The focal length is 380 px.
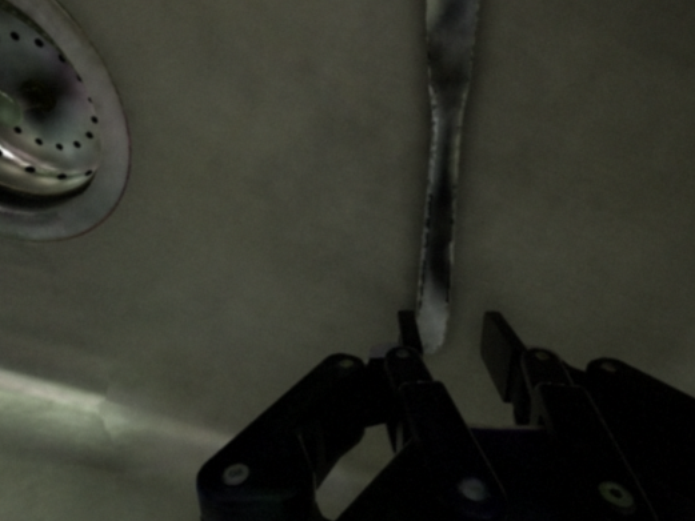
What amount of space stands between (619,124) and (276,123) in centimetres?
12.8

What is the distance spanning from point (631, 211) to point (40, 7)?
233 mm

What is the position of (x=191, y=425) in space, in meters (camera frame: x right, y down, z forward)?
(-0.082, 0.089, 0.206)

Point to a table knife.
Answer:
[460,15]

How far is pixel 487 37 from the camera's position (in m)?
0.13

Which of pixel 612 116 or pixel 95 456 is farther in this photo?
pixel 95 456

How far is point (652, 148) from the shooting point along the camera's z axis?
139mm

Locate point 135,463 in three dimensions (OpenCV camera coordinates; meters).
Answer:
(-0.102, 0.099, 0.189)

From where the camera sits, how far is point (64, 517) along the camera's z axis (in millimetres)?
165

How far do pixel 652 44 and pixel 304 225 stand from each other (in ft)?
0.46

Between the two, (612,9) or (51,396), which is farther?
(51,396)

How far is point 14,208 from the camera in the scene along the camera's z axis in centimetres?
18.7

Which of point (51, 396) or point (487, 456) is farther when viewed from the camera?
point (51, 396)

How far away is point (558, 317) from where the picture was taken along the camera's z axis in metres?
0.17

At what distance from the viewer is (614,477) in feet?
0.22

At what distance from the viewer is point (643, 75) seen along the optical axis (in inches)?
5.08

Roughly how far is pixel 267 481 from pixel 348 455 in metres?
0.16

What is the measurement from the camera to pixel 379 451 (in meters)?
0.22
